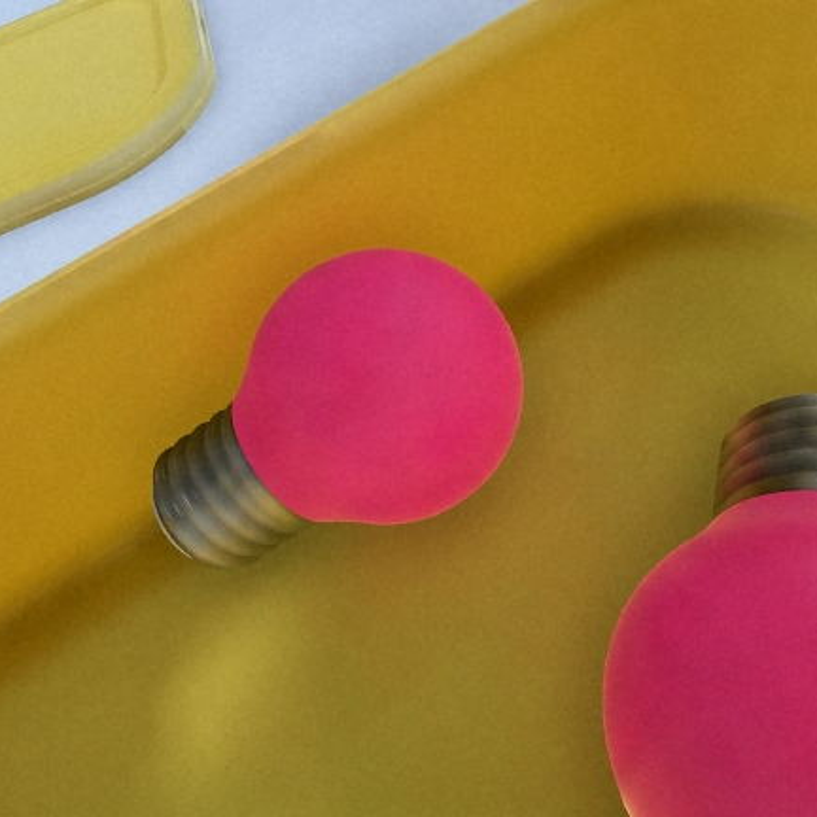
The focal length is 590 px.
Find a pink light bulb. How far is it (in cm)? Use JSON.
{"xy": [322, 422], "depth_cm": 7.5}
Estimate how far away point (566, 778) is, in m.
0.081
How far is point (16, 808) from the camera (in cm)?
9.4
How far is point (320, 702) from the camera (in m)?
0.093
